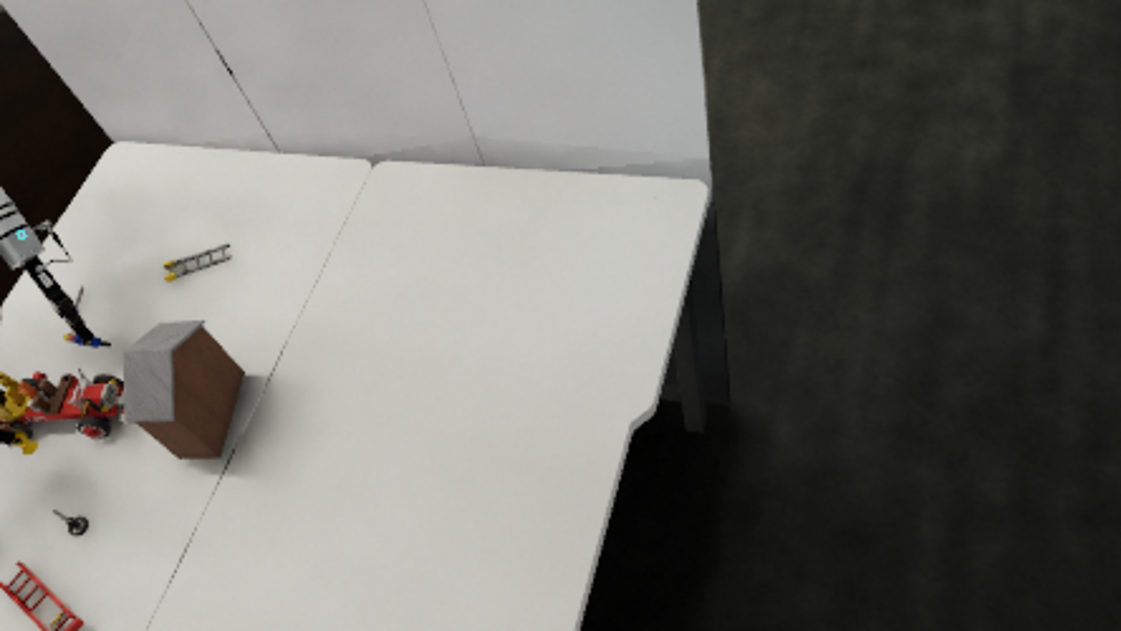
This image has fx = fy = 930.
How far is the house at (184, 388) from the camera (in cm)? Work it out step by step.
Real span ≈ 20.6 cm
Opposite edges: (184, 321), (184, 458)
Apparent span = 458 − 321 = 137 px
Depth = focal length × real span / apparent span = 930 × 20.6 / 137 = 139.8 cm
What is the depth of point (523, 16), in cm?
129.4
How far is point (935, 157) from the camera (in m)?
2.303
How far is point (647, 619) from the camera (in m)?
1.855
